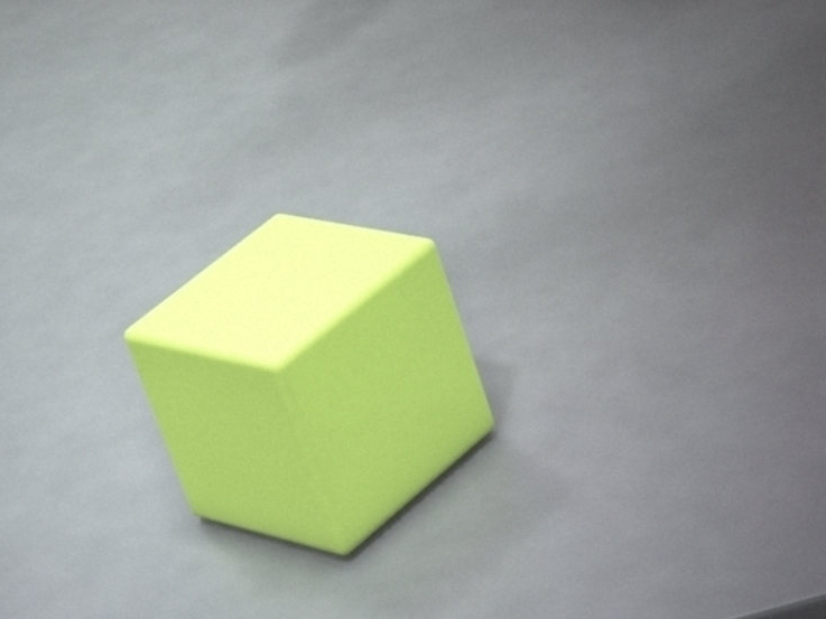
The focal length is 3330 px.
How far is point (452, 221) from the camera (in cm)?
49.8
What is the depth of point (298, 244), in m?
0.437
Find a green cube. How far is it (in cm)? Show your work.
Pixel: (361, 413)
Edge pixels: (164, 441), (461, 326)
Span in the image = √((461 - 164)² + (441 - 326)²) = 318 px
Real span ≈ 4.2 cm
Depth = focal length · real span / span in the image = 3330 · 4.2 / 318 = 44.0 cm
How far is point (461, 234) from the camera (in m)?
0.493
